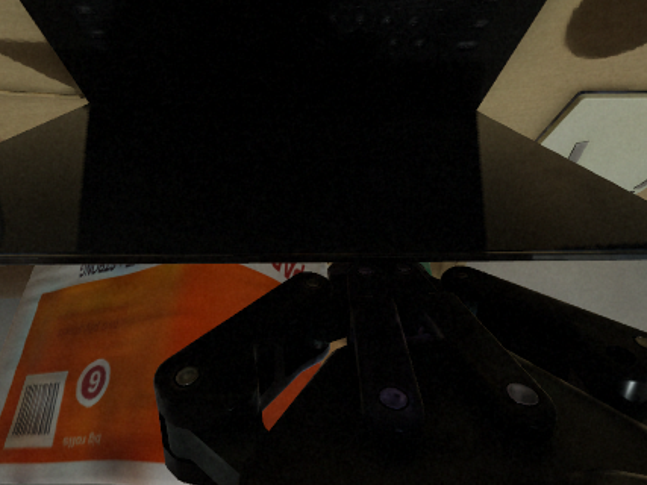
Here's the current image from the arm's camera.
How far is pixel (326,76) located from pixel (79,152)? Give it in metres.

0.182 m

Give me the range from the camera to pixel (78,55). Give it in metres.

0.248 m

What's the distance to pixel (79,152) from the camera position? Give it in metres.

0.198 m

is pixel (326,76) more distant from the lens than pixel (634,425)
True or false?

True

